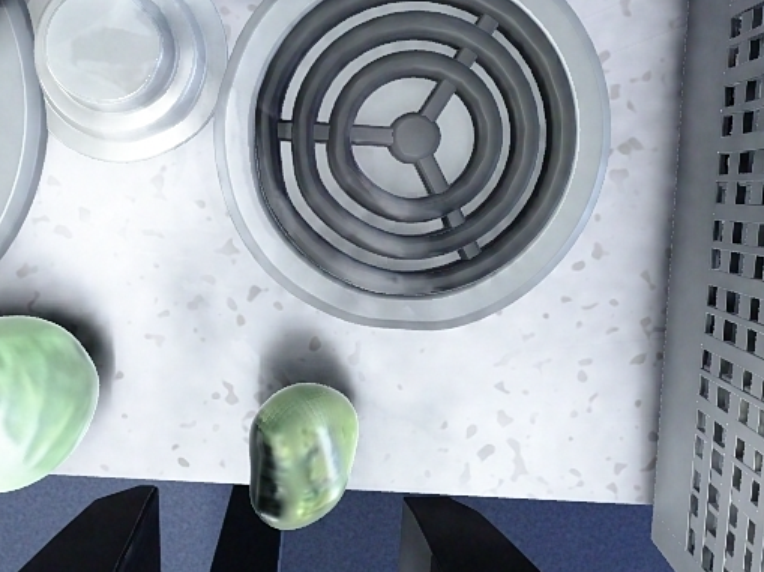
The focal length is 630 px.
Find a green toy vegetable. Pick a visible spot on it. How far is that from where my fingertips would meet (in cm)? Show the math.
Where the fingertips would meet: pixel (284, 551), depth ≈ 12.9 cm
Green toy vegetable: pixel (282, 440), depth ≈ 17.0 cm
Ahead = object depth − fingertip depth = 17.0 − 12.9 = 4.1 cm
Right of the fingertips ≈ -0.2 cm
Down from the fingertips ≈ -1.0 cm
Total distance = √(ahead² + right² + down²) = √(4.1² + (-0.2)² + (-1.0)²) = 4.2 cm
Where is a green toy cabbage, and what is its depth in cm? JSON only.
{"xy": [39, 397], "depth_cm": 16.8}
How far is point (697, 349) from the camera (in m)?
0.18
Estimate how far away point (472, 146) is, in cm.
19.5
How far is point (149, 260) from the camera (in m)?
0.21
